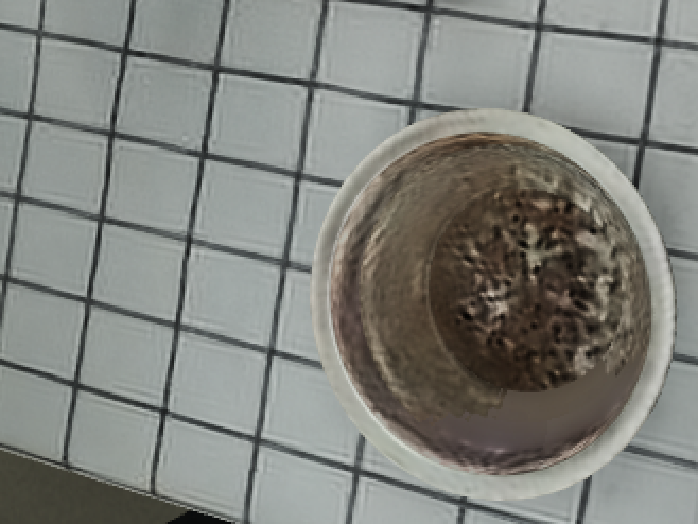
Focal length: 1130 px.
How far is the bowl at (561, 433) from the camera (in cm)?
38.6
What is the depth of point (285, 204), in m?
0.48
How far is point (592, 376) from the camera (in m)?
0.42
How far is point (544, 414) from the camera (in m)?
0.42
